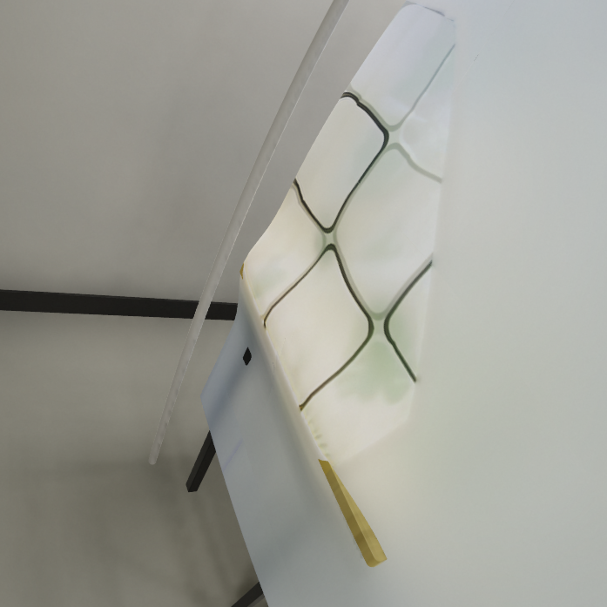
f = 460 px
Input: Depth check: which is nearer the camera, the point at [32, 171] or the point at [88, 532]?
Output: The point at [88, 532]
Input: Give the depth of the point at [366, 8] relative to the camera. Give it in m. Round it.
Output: Roughly 1.2 m
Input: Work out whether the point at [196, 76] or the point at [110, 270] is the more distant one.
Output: The point at [110, 270]
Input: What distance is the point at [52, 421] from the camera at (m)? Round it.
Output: Roughly 1.2 m
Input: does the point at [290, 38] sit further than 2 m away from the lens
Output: Nope
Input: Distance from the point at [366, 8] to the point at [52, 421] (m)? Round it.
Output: Roughly 1.6 m
